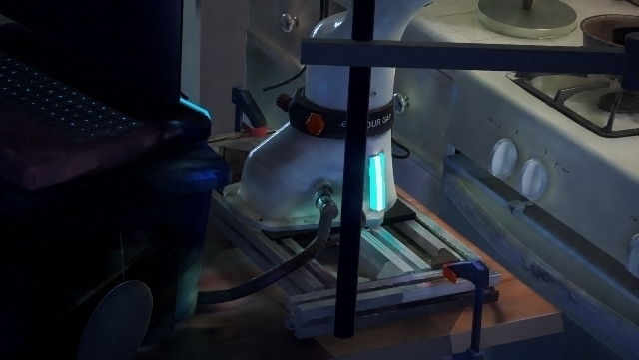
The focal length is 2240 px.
### Where along the depth axis is the dark curved tube seen at [231, 296], counting from the camera? In m, please. Answer in JSON.
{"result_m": 2.6}

### Camera distance of the dark grey oval disc seen at [131, 314]? In m, please. Answer in JSON.
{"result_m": 2.4}

### Tell me by how much the surface at [272, 30] is farther from the camera than the surface at [417, 343]. In m, please. Answer in JSON.
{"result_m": 1.2}

### From where this photo was taken, how far away is the stove knob seen at [508, 148]? In m, please. Answer in JSON.
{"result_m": 3.1}

### Would you say the burner grate seen at [579, 119] sits under 2 m away from the camera? Answer in JSON.
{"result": false}

### Which one is closer up, the surface at [141, 237] or the surface at [588, 183]? Answer in JSON.
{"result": "surface at [141, 237]"}

### Report the depth value at the surface at [606, 349]. In m, please. Answer in JSON.
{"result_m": 2.9}

### How far away does the surface at [400, 166] sit from the point where this was shot? In m, please. Answer in JSON.
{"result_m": 3.5}

